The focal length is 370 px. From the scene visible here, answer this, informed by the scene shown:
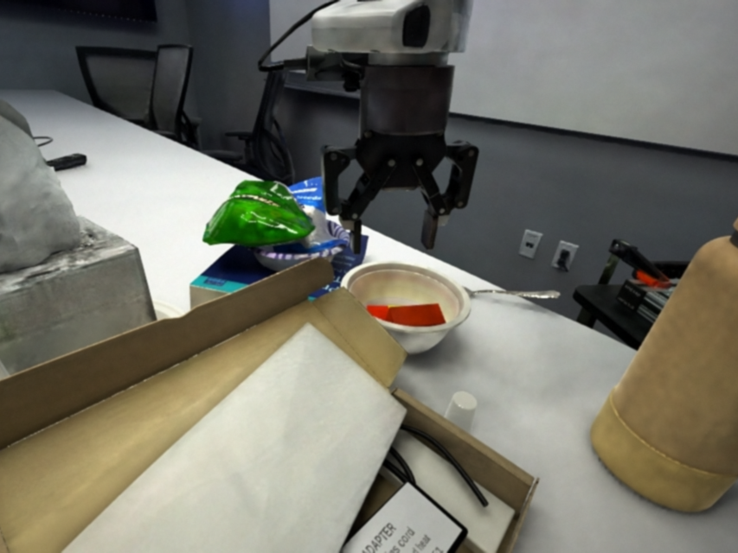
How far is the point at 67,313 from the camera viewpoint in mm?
289

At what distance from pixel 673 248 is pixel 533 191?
1.658 feet

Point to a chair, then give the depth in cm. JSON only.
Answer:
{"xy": [179, 128], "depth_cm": 186.9}

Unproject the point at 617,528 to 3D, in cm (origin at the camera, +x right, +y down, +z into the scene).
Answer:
(18.7, 19.1, 29.5)

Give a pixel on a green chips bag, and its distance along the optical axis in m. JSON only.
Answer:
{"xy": [252, 218], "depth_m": 0.447}

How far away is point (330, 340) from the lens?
1.115 feet

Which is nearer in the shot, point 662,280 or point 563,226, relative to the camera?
point 662,280

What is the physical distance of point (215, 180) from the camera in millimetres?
970

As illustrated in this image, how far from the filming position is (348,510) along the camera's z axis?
0.234 meters

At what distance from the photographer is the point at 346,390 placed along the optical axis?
0.974ft

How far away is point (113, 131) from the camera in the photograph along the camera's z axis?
140.3cm

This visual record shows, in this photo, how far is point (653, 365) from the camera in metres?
0.298

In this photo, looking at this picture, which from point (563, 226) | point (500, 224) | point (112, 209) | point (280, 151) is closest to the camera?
point (112, 209)

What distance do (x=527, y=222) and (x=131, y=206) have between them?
1474mm

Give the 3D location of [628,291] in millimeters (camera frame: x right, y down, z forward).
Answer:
(390, 23, 588)

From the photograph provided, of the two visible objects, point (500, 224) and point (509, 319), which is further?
point (500, 224)

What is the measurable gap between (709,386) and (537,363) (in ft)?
0.633

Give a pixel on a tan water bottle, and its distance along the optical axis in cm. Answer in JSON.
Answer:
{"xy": [690, 418], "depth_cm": 27.9}

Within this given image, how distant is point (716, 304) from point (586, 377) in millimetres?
212

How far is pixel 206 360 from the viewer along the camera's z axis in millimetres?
279
